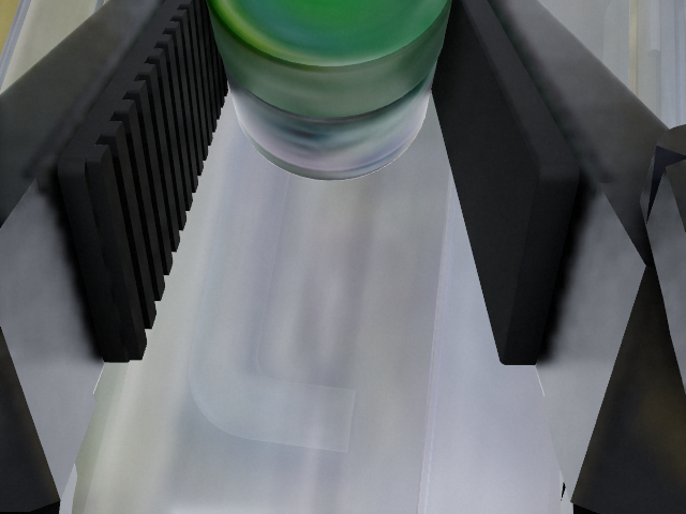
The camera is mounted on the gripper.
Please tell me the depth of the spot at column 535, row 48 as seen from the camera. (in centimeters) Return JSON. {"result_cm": 7.1}
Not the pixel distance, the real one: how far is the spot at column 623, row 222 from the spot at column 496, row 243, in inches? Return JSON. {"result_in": 0.8}
